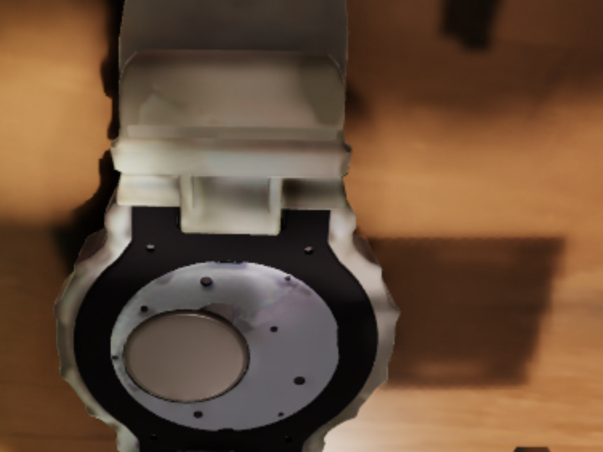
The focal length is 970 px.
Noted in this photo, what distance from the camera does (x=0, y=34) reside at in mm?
134

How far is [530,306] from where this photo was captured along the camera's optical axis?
17.0 centimetres

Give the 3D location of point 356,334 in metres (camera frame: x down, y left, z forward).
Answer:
(0.017, -0.008, 0.149)

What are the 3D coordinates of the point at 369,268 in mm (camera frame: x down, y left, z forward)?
(6, -10, 143)

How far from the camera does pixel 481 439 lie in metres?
0.188

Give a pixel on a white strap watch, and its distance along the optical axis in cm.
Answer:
(204, 230), 13.1 cm

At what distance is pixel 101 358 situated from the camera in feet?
0.485

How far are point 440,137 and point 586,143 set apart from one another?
0.022 metres

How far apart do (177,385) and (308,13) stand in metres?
0.064

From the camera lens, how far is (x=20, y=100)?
140mm

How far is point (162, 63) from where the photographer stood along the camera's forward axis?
0.113 metres

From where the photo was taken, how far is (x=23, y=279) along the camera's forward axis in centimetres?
15.8

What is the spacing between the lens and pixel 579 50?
5.66 inches
